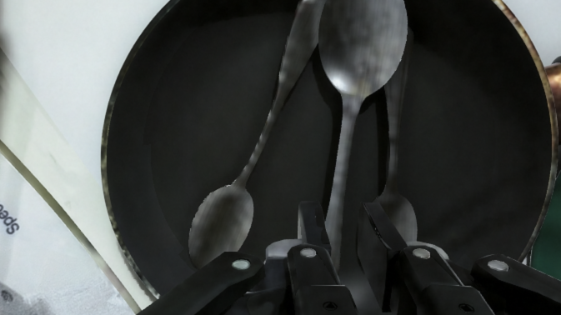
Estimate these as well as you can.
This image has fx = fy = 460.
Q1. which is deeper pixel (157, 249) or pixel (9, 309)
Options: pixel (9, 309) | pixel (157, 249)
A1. pixel (157, 249)

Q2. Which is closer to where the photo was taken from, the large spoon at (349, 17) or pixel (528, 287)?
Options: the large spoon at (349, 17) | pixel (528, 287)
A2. pixel (528, 287)

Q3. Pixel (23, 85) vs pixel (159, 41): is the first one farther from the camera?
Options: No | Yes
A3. Yes

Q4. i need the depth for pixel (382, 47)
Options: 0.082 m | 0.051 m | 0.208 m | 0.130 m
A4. 0.208 m

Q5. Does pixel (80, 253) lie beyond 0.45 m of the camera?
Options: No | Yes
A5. No

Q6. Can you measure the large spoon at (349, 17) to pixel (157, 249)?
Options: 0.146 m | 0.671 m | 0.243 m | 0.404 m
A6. 0.146 m

